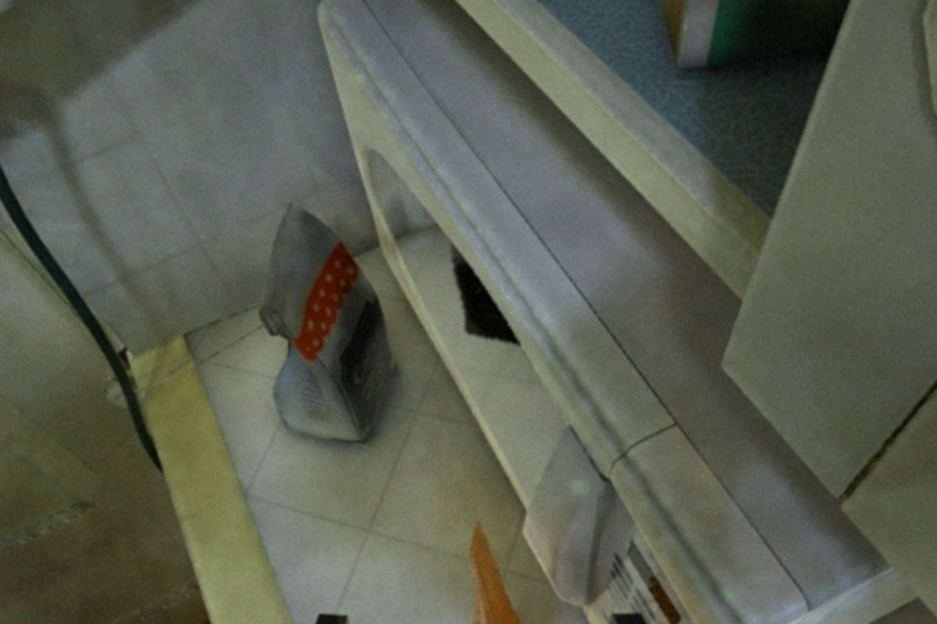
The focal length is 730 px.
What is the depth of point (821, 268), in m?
0.148
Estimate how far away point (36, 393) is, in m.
0.659
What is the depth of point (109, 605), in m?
1.263
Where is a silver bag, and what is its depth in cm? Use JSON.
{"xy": [304, 265], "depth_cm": 48.6}
